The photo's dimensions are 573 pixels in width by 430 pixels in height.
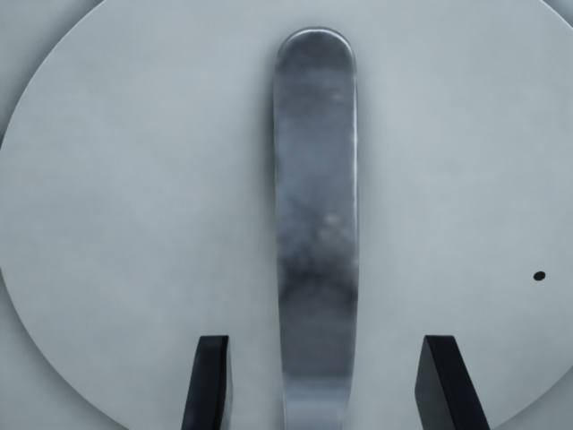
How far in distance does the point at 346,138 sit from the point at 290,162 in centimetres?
1.6

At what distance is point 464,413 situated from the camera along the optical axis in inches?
4.14

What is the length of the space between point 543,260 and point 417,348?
51 mm

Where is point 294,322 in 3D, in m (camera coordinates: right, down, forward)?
(0.002, 0.029, 0.143)

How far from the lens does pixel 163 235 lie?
6.43 inches

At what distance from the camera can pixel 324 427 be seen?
196 millimetres

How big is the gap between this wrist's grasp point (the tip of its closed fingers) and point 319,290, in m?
0.016

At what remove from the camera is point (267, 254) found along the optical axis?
0.167 metres

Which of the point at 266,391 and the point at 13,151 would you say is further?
the point at 266,391

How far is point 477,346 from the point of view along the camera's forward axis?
18.5 cm

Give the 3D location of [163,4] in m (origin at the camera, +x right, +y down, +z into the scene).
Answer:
(-0.030, -0.052, 0.131)

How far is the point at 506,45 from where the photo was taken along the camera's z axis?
135 mm

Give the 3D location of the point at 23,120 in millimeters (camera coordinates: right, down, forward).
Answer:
(-72, -26, 146)

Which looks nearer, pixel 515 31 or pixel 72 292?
pixel 515 31

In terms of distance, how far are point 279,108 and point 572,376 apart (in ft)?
0.517

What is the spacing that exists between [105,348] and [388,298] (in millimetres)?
100

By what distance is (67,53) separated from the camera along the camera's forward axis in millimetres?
137

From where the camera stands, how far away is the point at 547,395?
209 mm

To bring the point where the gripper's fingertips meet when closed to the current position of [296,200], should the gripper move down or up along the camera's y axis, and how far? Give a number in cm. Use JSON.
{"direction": "up", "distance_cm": 3.8}

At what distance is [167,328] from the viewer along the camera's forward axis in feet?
0.597

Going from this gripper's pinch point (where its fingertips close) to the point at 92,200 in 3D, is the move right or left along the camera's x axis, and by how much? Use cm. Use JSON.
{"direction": "left", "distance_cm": 6.7}

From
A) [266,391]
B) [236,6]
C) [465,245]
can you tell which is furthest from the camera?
[266,391]

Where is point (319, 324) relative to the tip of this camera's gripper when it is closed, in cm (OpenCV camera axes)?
(-0.1, -0.5, 1.1)

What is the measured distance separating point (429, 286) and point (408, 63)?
73 mm

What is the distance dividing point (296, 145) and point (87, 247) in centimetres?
7.6

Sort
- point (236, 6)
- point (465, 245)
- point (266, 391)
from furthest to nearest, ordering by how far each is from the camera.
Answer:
point (266, 391)
point (465, 245)
point (236, 6)
